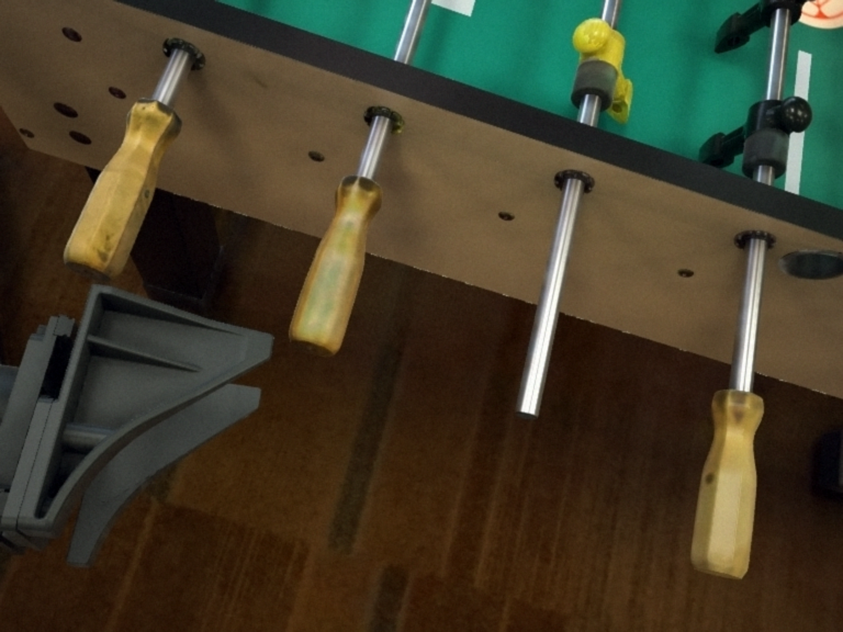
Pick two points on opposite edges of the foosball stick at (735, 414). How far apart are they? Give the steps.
Physical size ≈ 24.7 cm
Opposite edges: (717, 575), (755, 239)
Size in pixels = √((755 − 717)² + (575 − 239)²) = 338 px
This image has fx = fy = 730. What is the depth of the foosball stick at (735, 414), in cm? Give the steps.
Distance from the camera = focal length × physical size ÷ size in pixels = 730 × 24.7 ÷ 338 = 53.3 cm
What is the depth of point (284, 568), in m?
1.192
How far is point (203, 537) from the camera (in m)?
1.184
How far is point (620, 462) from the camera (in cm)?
134.7
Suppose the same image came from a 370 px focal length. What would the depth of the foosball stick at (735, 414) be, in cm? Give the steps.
Distance from the camera = focal length × physical size ÷ size in pixels = 370 × 24.7 ÷ 338 = 27.0 cm
